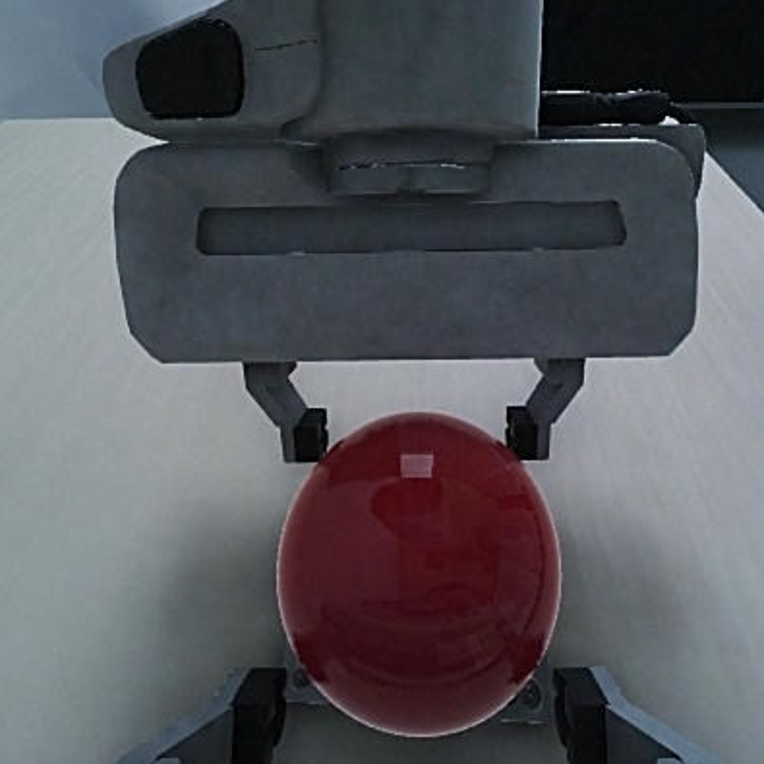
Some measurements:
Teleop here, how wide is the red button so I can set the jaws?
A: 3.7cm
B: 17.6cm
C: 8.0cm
C
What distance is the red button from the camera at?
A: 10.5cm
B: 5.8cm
A
